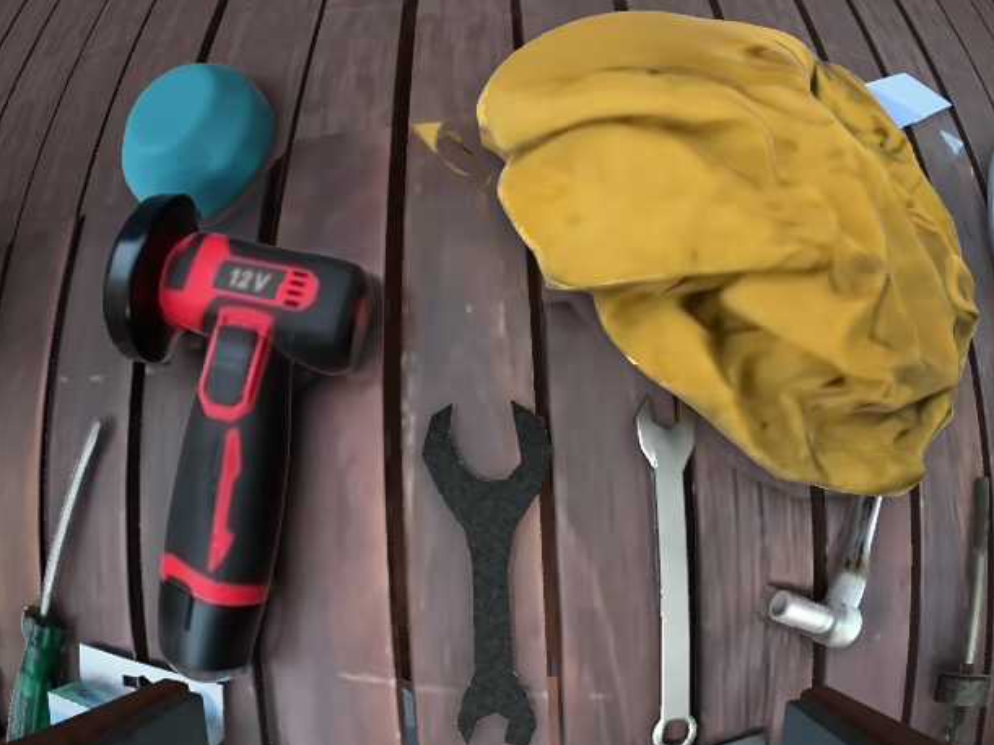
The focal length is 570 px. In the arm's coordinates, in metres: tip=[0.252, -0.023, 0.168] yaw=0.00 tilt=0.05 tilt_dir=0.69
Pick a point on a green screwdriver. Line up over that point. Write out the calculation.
Green screwdriver: at (43, 622)
Where the gripper would land: (492, 588)
Gap right in the picture ~ -0.246 m
Gap up in the picture ~ -0.037 m
Picture right, in the arm's axes = (cos(yaw), sin(yaw)) = (cos(0.00), sin(0.00)) = (1.000, 0.000)
Picture up, in the arm's axes = (-sin(yaw), cos(yaw)) = (0.000, 1.000)
Move = gap right * picture right + gap up * picture up = -0.246 * (1.000, 0.000) + (-0.037) * (0.000, 1.000) = (-0.246, -0.037) m
Target = tip + move = (0.252, -0.023) + (-0.246, -0.037) = (0.006, -0.060) m
Length of the move = sqrt((-0.246)**2 + (-0.037)**2) = 0.249 m
Lined up to begin with (within 0.02 m)? 0.249 >= 0.02, so no
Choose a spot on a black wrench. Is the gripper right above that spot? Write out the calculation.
Black wrench: at (485, 529)
Where the gripper would land: (492, 588)
Gap right in the picture ~ -0.003 m
Gap up in the picture ~ 0.027 m
Picture right, in the arm's axes = (cos(yaw), sin(yaw)) = (cos(0.00), sin(0.00)) = (1.000, 0.000)
Picture up, in the arm's axes = (-sin(yaw), cos(yaw)) = (0.000, 1.000)
Move = gap right * picture right + gap up * picture up = -0.003 * (1.000, 0.000) + 0.027 * (0.000, 1.000) = (-0.003, 0.027) m
Target = tip + move = (0.252, -0.023) + (-0.003, 0.027) = (0.249, 0.004) m
Length of the move = sqrt((-0.003)**2 + 0.027**2) = 0.027 m
Lined up (within 0.02 m)? 0.027 >= 0.02, so no
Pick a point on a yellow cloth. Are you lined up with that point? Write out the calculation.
Yellow cloth: at (841, 376)
Where the gripper would land: (492, 588)
Gap right in the picture ~ 0.150 m
Gap up in the picture ~ 0.089 m
Picture right, in the arm's axes = (cos(yaw), sin(yaw)) = (cos(0.00), sin(0.00)) = (1.000, 0.000)
Picture up, in the arm's axes = (-sin(yaw), cos(yaw)) = (0.000, 1.000)
Move = gap right * picture right + gap up * picture up = 0.150 * (1.000, 0.000) + 0.089 * (0.000, 1.000) = (0.150, 0.089) m
Target = tip + move = (0.252, -0.023) + (0.150, 0.089) = (0.402, 0.066) m
Length of the move = sqrt(0.150**2 + 0.089**2) = 0.174 m
Lined up (within 0.02 m)? 0.174 >= 0.02, so no
